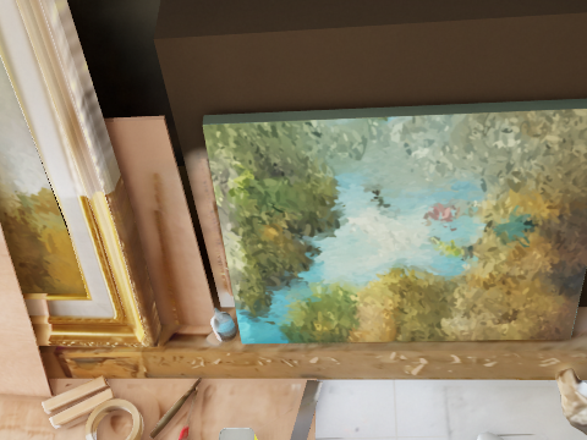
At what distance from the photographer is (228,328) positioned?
1408 millimetres

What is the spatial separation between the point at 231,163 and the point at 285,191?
0.313 feet

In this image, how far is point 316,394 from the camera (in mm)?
1445

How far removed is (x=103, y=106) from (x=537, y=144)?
2.745 feet

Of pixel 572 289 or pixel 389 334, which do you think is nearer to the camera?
pixel 572 289

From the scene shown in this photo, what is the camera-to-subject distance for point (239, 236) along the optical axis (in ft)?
4.29

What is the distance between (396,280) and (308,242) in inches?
6.36

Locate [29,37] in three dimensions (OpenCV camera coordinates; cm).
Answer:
(-36.0, -25.0, 108.3)

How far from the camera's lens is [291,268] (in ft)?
4.38

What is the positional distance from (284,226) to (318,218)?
5.9cm

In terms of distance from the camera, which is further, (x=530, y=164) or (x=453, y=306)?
(x=453, y=306)

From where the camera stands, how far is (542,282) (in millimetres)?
1299

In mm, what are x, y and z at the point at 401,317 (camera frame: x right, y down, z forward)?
(185, 167, 1367)

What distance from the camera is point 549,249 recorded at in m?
1.26

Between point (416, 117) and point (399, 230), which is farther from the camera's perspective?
point (399, 230)

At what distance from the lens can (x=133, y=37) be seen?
4.630 ft

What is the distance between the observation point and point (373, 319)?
1.38 metres
